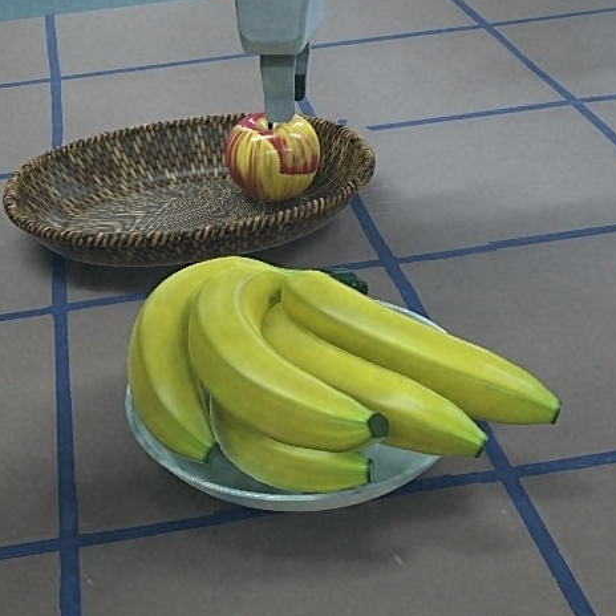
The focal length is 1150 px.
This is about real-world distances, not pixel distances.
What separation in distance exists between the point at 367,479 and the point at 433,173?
1.470 feet

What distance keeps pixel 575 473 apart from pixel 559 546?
59 mm

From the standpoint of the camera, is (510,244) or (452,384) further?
(510,244)

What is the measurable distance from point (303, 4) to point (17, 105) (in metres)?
0.587

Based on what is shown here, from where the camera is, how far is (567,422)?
2.204ft

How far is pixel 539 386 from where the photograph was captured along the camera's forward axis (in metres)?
0.606

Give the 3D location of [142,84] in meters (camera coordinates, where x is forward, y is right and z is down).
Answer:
(1.184, -0.173, -0.234)

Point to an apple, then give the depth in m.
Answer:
(271, 177), 0.889 m

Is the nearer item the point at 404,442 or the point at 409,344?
the point at 404,442

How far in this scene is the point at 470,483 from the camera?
2.062ft

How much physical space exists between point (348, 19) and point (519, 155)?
0.424 meters

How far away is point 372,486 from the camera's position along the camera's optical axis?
0.579 meters

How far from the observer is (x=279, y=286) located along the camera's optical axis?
0.687 metres

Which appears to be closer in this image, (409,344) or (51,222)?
(409,344)

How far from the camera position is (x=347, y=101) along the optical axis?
1.112 m

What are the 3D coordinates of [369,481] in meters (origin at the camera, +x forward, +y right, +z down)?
(0.570, 0.030, 0.085)

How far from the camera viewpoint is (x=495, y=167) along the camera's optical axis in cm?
96.8

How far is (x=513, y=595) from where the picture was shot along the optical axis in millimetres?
560
